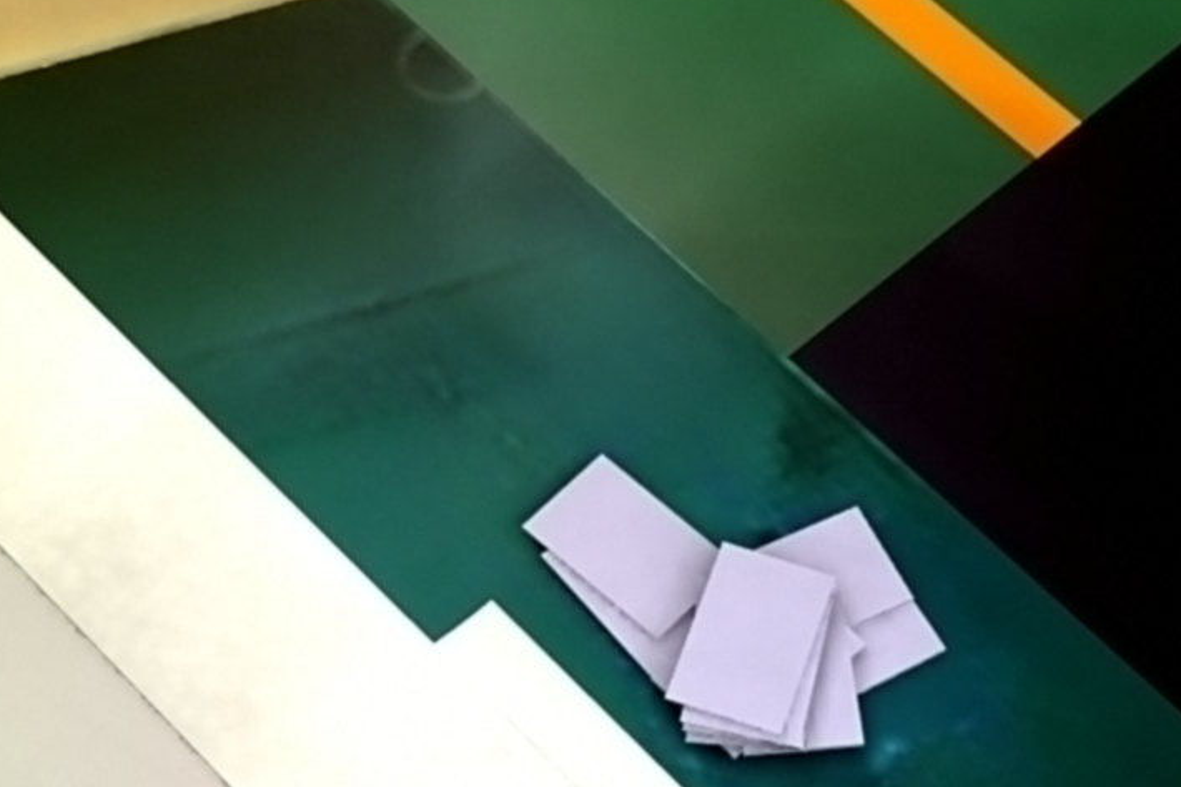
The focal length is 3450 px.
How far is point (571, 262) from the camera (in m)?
1.66
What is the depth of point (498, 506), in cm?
158.6
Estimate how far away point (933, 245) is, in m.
2.25
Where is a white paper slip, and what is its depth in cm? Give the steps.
Position in the image: (739, 664)
Opposite edges: (695, 618), (808, 657)
Apparent size = sqrt((808 - 695)^2 + (657 - 618)^2) = 120 px
Real size ≈ 5.3 cm
Distance from the camera = focal length * real size / apparent size = 3450 * 5.3 / 120 = 152.4 cm
